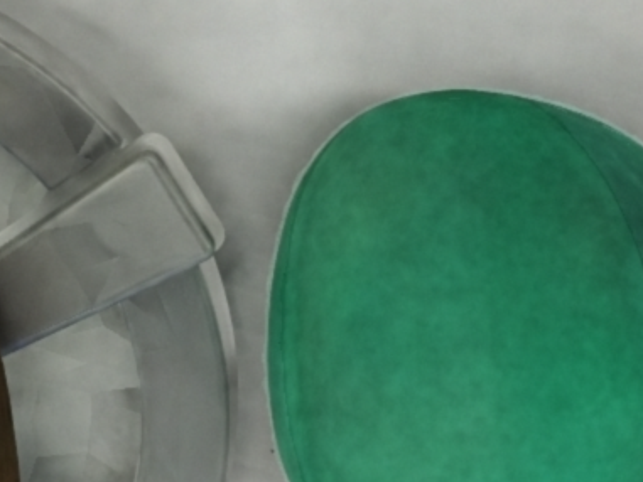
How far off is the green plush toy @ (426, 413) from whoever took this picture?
23.2 centimeters
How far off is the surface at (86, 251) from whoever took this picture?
25.7 centimeters
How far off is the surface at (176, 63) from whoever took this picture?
27.7 centimeters
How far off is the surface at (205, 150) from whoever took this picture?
28.0 centimeters
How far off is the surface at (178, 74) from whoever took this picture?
27.7 centimeters
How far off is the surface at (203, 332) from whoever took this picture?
27.5 centimeters
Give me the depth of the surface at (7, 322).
26.0 centimeters
